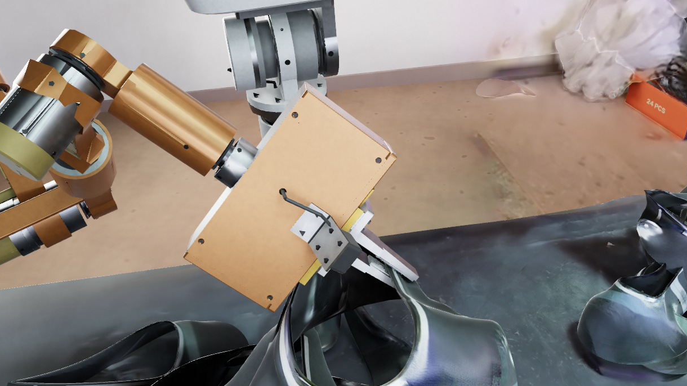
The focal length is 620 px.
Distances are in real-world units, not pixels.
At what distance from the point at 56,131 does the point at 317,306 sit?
0.860 feet

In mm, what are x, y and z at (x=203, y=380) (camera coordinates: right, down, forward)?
(-155, 206, 682)

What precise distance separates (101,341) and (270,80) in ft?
1.457

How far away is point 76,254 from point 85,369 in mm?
1501

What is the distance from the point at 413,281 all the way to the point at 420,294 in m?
0.014

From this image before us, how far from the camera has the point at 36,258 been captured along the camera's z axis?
2106 mm

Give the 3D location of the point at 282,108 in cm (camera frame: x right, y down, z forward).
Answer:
(-8.9, -12.4, 91.0)

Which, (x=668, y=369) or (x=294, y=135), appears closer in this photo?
(x=294, y=135)

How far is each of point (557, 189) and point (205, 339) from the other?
181.1cm

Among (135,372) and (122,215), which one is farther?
(122,215)

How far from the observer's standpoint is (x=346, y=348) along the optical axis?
0.787 meters

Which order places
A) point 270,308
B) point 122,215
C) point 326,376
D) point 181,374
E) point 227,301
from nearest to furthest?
1. point 270,308
2. point 326,376
3. point 181,374
4. point 227,301
5. point 122,215

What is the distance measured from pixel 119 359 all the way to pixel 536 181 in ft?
6.124

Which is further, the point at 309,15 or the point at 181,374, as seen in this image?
the point at 309,15

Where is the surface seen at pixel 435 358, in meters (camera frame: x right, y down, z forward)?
(0.061, 0.110, 0.411)

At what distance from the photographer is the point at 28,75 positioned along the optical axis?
400 mm

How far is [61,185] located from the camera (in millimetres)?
582

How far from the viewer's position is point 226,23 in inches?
34.14

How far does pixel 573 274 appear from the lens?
862 mm

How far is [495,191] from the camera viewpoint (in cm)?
229.4

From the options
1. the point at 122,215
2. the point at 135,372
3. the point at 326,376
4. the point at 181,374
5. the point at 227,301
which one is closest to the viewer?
the point at 326,376

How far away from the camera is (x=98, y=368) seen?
760 millimetres

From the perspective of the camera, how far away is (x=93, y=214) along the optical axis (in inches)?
28.11
